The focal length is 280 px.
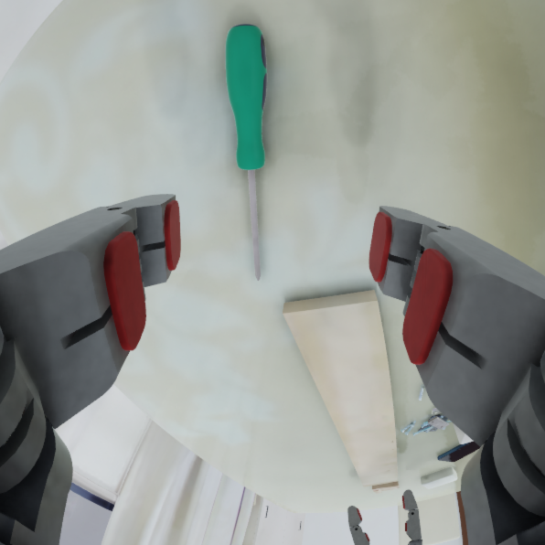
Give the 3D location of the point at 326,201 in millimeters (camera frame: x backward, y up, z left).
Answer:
(-200, 53, -41)

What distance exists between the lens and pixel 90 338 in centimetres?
5.1

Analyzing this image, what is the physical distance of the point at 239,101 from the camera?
14.7cm

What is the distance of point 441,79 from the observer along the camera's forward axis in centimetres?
13.6

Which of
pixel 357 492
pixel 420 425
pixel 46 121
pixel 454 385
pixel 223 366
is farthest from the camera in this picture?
pixel 357 492

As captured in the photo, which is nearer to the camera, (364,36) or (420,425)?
(364,36)

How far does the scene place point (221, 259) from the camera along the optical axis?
0.782ft

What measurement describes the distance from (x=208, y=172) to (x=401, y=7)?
0.20m

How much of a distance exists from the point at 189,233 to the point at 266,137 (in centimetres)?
10.4

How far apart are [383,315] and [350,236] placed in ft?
0.29

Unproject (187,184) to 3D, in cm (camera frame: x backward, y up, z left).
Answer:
(-20.6, 7.1, 6.8)

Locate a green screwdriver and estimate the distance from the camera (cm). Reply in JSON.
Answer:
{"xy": [247, 93], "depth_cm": 14.3}

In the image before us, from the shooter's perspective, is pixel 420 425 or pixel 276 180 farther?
pixel 420 425

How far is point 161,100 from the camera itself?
172 mm

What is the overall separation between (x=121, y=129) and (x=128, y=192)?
0.188 ft

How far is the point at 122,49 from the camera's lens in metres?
0.15

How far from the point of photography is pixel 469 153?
0.16 m

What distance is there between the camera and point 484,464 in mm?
32

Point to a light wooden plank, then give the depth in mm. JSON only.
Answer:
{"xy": [354, 328], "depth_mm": 238}
